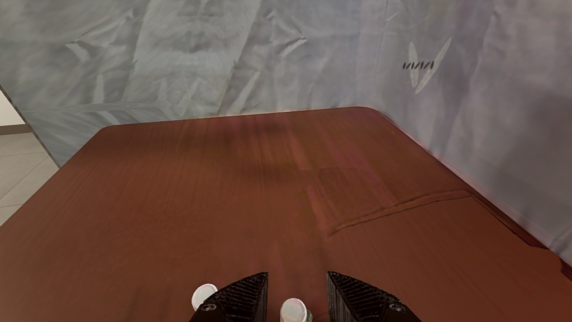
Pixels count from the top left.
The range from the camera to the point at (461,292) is 8.1 inches.
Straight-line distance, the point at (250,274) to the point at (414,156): 12.7 inches.
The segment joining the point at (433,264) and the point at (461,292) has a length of 1.1 inches.
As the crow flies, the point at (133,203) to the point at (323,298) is 10.1 inches.
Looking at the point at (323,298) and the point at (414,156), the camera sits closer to the point at (323,298).
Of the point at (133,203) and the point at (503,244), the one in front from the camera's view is the point at (503,244).
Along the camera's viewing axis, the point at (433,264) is 8.9 inches out.
